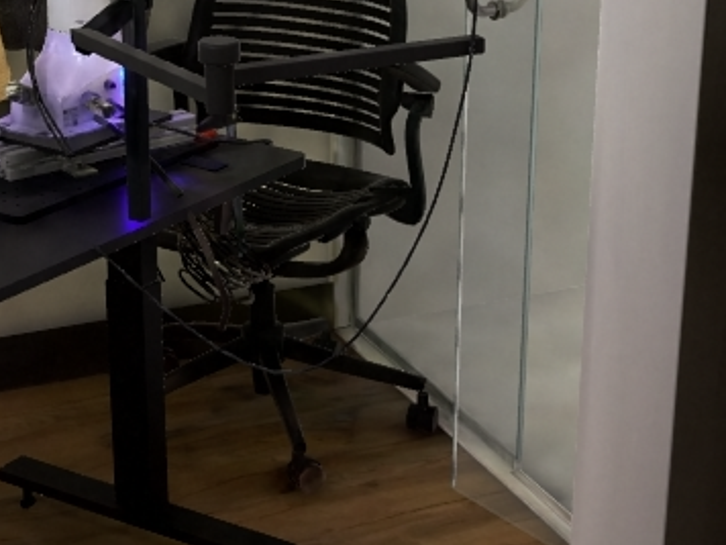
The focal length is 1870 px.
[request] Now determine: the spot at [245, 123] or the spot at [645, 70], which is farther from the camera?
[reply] the spot at [245, 123]
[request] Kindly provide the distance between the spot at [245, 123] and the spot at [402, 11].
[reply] about 55cm
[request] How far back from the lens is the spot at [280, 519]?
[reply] about 339cm
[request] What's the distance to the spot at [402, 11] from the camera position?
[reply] about 348cm
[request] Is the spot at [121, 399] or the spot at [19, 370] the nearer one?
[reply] the spot at [121, 399]
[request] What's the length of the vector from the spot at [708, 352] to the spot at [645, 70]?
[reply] about 21cm
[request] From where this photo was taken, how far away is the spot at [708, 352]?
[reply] about 138cm
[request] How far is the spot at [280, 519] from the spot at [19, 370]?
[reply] about 77cm
